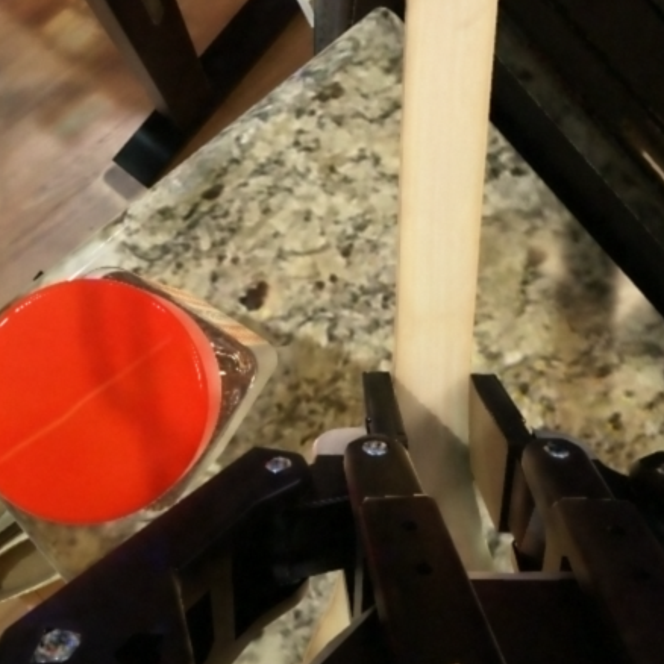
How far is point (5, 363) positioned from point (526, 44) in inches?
8.24

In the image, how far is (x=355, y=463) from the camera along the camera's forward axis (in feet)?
0.394

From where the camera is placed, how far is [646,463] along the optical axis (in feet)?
0.402

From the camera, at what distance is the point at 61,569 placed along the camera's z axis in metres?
0.298

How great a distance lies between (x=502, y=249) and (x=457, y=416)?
6.07 inches

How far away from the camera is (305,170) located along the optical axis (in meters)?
0.300

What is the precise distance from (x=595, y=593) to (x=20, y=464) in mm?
120

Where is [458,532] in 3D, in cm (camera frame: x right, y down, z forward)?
(3.1, 4.9, 16.5)

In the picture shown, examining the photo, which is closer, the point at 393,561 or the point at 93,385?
the point at 393,561

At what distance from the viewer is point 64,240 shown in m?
1.141

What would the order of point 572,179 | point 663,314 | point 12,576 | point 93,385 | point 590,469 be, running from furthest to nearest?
point 12,576 > point 663,314 > point 572,179 > point 93,385 > point 590,469

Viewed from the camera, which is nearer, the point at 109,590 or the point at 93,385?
the point at 109,590

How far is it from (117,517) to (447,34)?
14.2cm

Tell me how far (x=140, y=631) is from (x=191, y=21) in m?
1.241

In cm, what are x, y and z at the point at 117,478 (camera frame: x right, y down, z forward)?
(-4.8, 3.2, 14.9)

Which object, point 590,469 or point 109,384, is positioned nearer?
point 590,469

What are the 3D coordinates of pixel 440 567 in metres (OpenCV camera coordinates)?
(0.014, 0.031, 0.088)

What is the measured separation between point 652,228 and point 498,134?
82mm

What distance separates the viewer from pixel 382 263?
30.1 centimetres

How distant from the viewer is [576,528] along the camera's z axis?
9.8 cm

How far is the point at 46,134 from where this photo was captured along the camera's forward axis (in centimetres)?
114.3

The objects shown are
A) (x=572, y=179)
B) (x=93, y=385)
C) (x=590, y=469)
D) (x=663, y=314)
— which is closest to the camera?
(x=590, y=469)

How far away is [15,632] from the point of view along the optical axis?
0.268 ft
